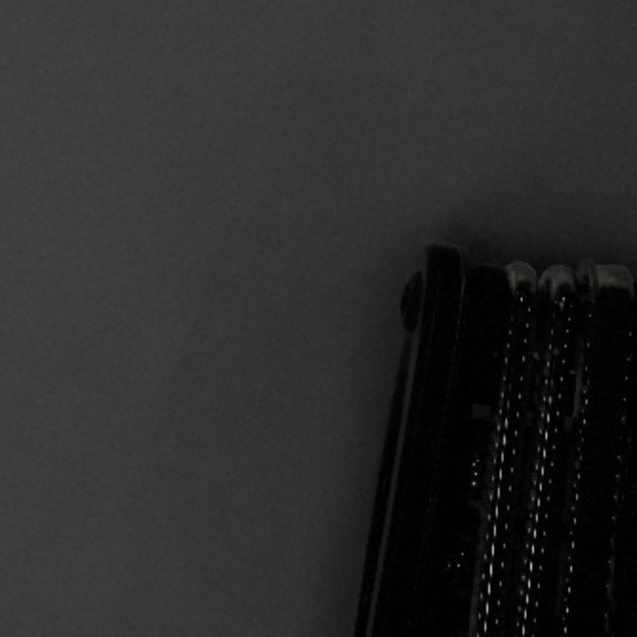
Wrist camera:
**Question:** Along the viewing direction, how far away is the spot at pixel (386, 107) (inches)? Just the number.
**Answer:** 9.2

**Question:** From the camera, how far is the black multitool @ (546, 605) (inches)? Just the number.
**Answer:** 8.8

**Question:** Give me the range from the camera to the spot at pixel (401, 346). [inches] Just the number.
**Answer:** 9.2

**Question:** Estimate depth: the spot at pixel (323, 65). [inches] Just the number.
**Answer:** 9.1

**Question:** For the log: distance between the spot at pixel (6, 506) and the black multitool @ (546, 605) (inches)? Just the number.
**Answer:** 3.3

**Question:** How far is the spot at pixel (222, 309) from where the picture was taken (inches)? Just the number.
**Answer:** 9.4

**Question:** the camera and the spot at pixel (418, 479) more than 3in apart?
**Answer:** yes

